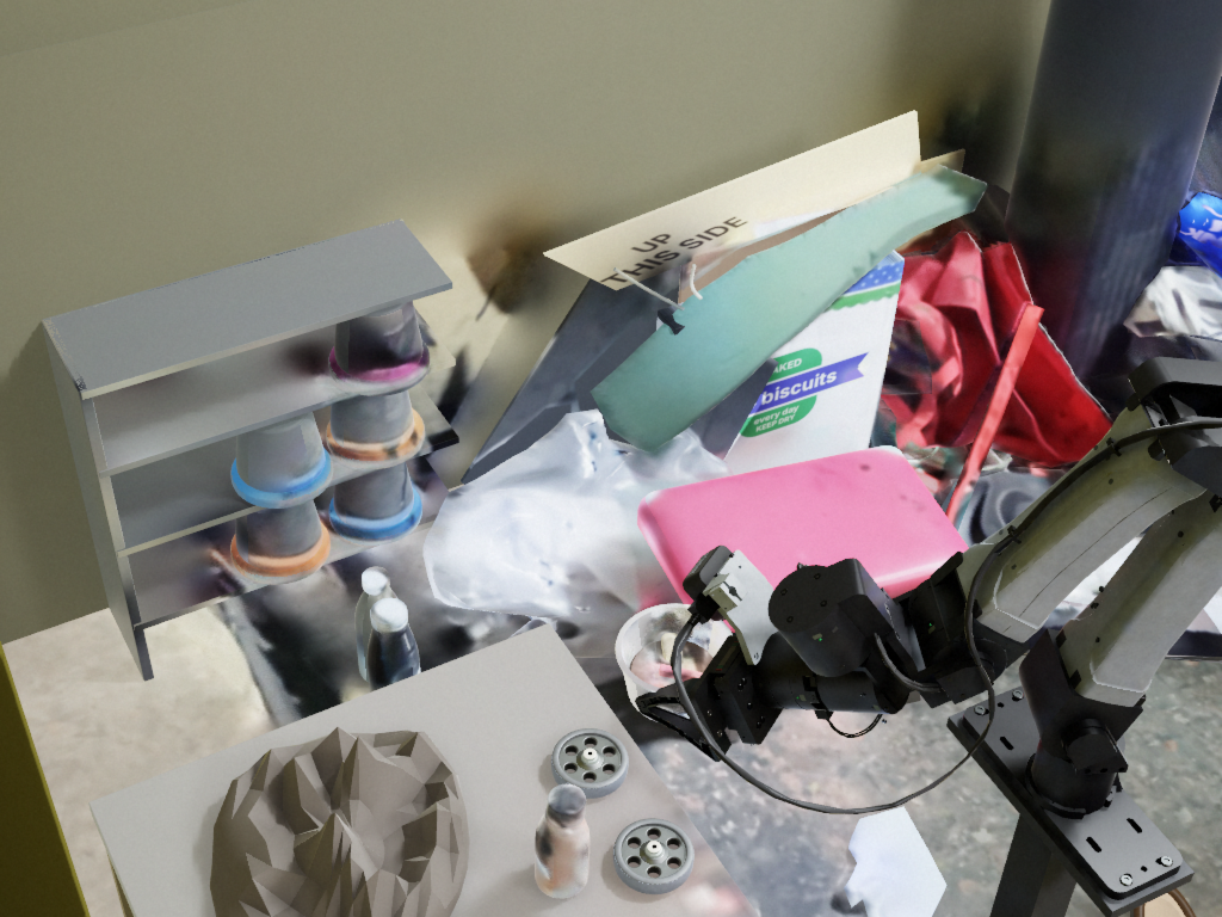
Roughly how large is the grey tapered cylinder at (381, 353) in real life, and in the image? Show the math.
Physical span ≈ 10.3 cm
Edge pixels: (329, 370), (423, 340)
Apparent span = √((423 − 329)² + (370 − 340)²) = 99 px
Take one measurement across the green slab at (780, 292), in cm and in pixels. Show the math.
Physical span ≈ 49.1 cm
Edge pixels: (607, 424), (946, 167)
Apparent span = √((946 − 607)² + (424 − 167)²) = 425 px
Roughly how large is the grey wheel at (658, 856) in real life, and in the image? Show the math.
Physical span ≈ 5.5 cm
Edge pixels: (613, 856), (694, 856)
Apparent span = 694 − 613 = 81 px
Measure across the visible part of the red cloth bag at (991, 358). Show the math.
Physical span ≈ 20.4 cm
Edge pixels: (895, 414), (1043, 328)
Apparent span = √((1043 − 895)² + (414 − 328)²) = 171 px
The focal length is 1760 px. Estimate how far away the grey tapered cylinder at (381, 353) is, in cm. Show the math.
Depth = focal length × physical span / apparent span = 1760 × 10.3 / 99 = 183.1 cm
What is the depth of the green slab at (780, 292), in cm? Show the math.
Depth = focal length × physical span / apparent span = 1760 × 49.1 / 425 = 203.3 cm
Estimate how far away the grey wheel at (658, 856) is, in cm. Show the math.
Depth = focal length × physical span / apparent span = 1760 × 5.5 / 81 = 119.5 cm
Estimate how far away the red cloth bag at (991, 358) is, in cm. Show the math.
Depth = focal length × physical span / apparent span = 1760 × 20.4 / 171 = 210.0 cm
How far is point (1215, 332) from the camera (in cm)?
201.0
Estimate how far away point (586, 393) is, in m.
2.034
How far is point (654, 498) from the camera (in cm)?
185.1
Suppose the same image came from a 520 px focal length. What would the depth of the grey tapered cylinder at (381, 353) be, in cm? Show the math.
Depth = focal length × physical span / apparent span = 520 × 10.3 / 99 = 54.1 cm
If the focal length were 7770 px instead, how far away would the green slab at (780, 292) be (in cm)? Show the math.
Depth = focal length × physical span / apparent span = 7770 × 49.1 / 425 = 897.7 cm
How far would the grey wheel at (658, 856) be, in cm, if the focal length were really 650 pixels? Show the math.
Depth = focal length × physical span / apparent span = 650 × 5.5 / 81 = 44.1 cm
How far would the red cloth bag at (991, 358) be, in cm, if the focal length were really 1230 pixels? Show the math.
Depth = focal length × physical span / apparent span = 1230 × 20.4 / 171 = 146.7 cm
